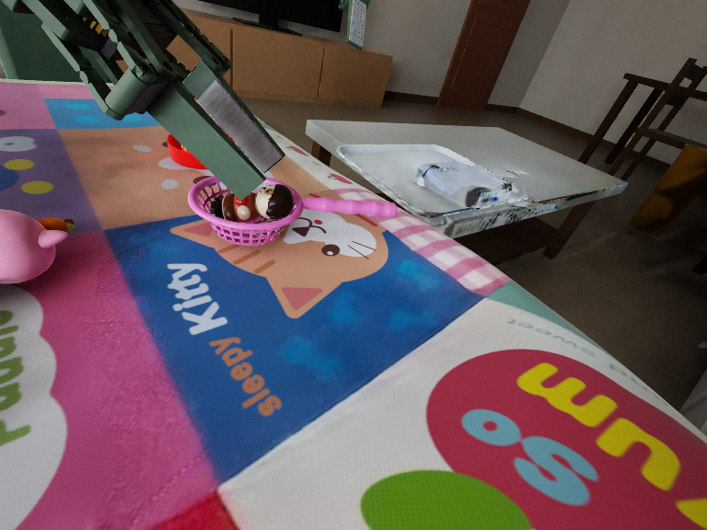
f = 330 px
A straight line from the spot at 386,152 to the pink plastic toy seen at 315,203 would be 68.4 cm long.
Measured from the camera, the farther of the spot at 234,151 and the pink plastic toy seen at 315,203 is the pink plastic toy seen at 315,203.
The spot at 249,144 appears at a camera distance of 25.6 cm.
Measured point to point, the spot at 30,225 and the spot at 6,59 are 57.7 cm apart.
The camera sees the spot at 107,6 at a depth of 16.4 cm.
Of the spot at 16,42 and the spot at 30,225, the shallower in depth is the spot at 30,225.
